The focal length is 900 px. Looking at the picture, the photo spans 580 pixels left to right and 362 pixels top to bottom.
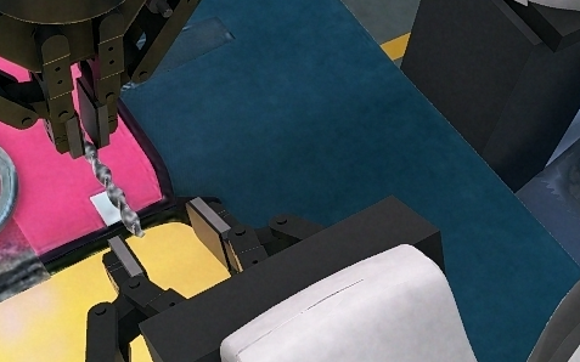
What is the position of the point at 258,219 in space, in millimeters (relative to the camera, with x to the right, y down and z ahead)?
(-23, 28, 667)

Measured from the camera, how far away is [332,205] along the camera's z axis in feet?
2.229

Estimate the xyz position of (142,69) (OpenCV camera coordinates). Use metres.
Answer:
(-0.071, -0.054, 0.438)

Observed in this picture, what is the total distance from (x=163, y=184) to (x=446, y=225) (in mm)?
214

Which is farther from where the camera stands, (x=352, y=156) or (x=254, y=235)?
(x=352, y=156)

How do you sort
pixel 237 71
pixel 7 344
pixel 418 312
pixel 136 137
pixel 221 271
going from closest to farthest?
pixel 418 312 → pixel 7 344 → pixel 221 271 → pixel 136 137 → pixel 237 71

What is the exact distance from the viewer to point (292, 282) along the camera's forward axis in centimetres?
26.4

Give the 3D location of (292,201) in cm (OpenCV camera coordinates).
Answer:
(0.2, 1.5, 67.8)

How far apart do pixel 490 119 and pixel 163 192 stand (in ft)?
1.221

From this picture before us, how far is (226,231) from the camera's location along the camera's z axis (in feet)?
1.332

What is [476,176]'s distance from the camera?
2.317 ft

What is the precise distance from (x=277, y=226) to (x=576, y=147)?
575 millimetres

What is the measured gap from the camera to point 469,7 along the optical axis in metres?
0.846

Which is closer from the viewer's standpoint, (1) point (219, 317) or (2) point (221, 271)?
(1) point (219, 317)

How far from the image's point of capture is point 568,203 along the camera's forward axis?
89.1 centimetres

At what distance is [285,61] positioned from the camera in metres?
0.752

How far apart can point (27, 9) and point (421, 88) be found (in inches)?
26.79

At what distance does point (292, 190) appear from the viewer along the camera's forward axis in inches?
26.91

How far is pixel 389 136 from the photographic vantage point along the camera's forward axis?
0.719 metres

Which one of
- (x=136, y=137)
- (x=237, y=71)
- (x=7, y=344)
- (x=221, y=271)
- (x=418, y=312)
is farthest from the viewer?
(x=237, y=71)

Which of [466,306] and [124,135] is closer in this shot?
[466,306]

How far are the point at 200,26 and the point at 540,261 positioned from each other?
336 mm

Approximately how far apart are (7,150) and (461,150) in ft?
1.149
